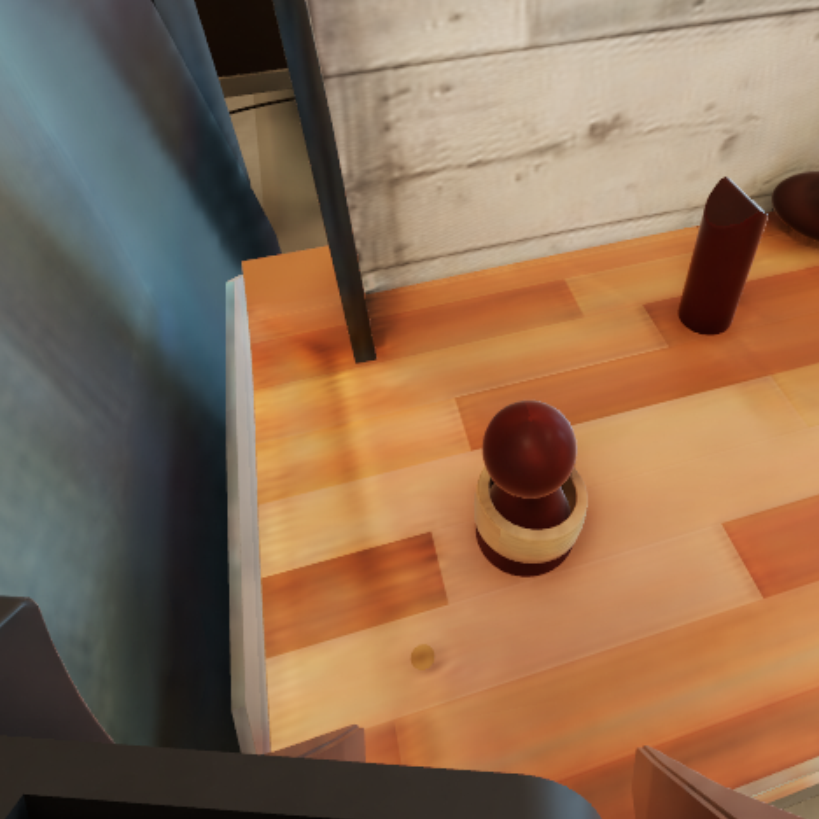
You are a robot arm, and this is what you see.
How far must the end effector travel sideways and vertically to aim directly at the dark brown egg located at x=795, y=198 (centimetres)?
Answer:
right 14.4 cm, then up 7.5 cm
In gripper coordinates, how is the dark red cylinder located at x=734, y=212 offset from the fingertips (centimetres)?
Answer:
right 8.9 cm, then up 8.1 cm, then forward 18.9 cm
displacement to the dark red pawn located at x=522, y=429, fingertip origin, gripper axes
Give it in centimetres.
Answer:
right 0.2 cm, then up 3.0 cm, then forward 8.6 cm
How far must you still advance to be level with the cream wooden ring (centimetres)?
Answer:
9.6 cm
